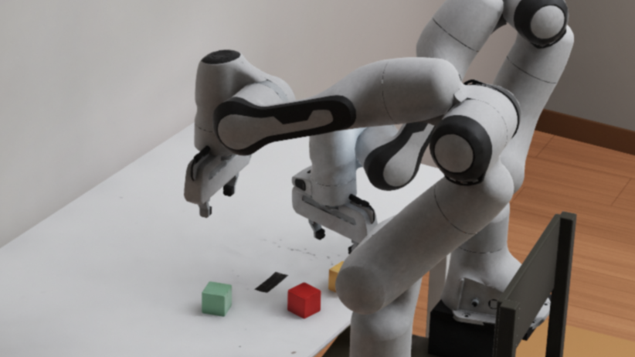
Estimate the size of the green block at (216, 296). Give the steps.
True size ≈ 6.4 cm
Endpoints: (214, 315), (219, 282)
Size in the image = √((219 − 214)² + (315 − 282)²) = 33 px
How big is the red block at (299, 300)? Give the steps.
True size ≈ 6.4 cm
Endpoints: (287, 300), (320, 300)
Size in the image = 320 − 287 = 33 px
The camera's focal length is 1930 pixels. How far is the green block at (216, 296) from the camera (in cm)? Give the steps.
Depth = focal length × true size / size in the image = 1930 × 6.4 / 33 = 374.3 cm
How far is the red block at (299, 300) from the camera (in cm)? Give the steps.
Depth = focal length × true size / size in the image = 1930 × 6.4 / 33 = 374.3 cm
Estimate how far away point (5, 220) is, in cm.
395.9
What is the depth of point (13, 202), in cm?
396.6
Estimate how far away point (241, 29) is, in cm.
461.8
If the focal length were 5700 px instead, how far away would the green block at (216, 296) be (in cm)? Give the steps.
Depth = focal length × true size / size in the image = 5700 × 6.4 / 33 = 1105.5 cm
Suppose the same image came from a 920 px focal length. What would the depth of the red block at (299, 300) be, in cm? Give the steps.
Depth = focal length × true size / size in the image = 920 × 6.4 / 33 = 178.4 cm
